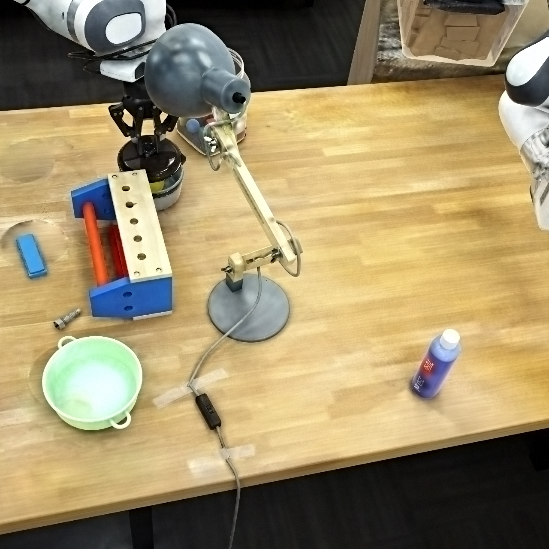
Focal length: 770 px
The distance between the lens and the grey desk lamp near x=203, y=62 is 1.2 metres.
